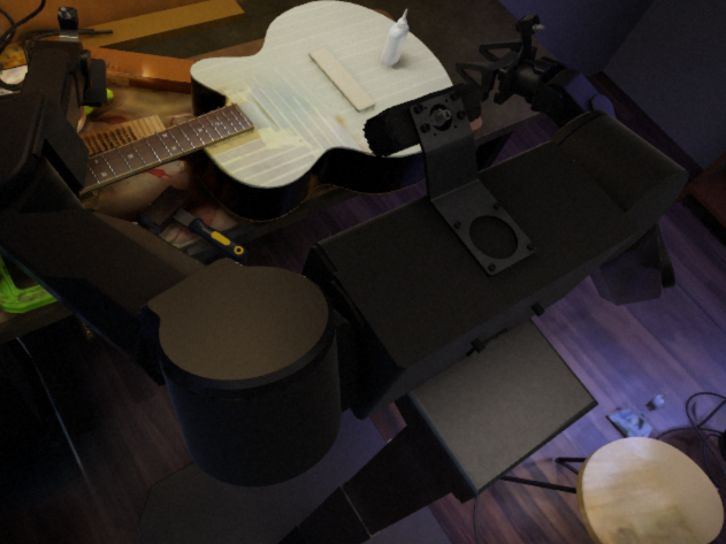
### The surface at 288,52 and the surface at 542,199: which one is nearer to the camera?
The surface at 542,199

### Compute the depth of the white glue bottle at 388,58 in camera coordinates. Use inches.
Around 44.5 inches

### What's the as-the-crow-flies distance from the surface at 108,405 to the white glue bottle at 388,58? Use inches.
Around 47.6 inches

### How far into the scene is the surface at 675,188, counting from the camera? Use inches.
Around 23.8 inches

